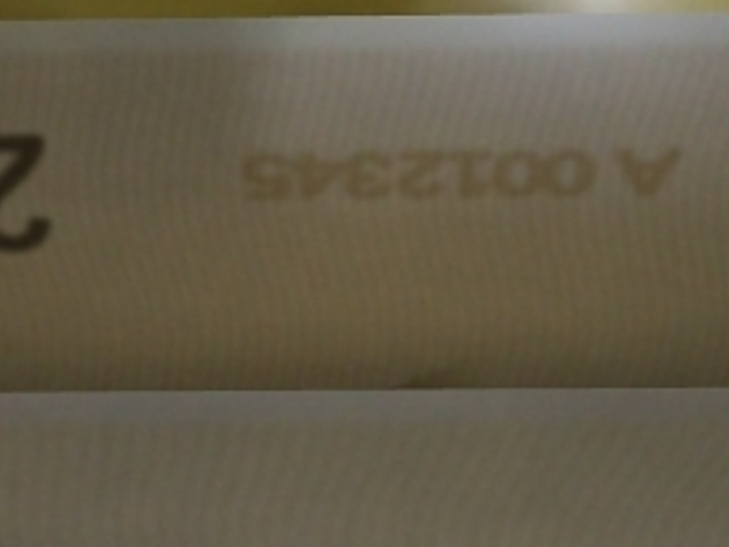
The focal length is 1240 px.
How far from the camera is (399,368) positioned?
7.5 cm

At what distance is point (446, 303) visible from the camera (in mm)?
74

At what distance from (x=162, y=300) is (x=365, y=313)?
12 mm

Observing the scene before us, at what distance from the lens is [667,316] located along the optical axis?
7.5cm

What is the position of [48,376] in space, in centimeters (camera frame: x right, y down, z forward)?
(-1.9, 0.6, 7.5)

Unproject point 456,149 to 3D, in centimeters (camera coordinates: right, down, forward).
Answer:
(0.5, -0.7, 7.0)

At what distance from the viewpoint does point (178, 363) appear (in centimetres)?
7.5

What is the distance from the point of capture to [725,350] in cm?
7.6

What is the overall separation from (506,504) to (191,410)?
0.046 ft

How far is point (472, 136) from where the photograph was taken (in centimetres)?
7.0

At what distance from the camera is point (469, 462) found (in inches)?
1.97

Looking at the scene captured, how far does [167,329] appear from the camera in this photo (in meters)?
0.074

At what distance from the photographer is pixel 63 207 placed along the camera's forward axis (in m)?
0.071

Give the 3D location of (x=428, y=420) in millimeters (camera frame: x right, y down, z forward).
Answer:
(2, 6, 48)
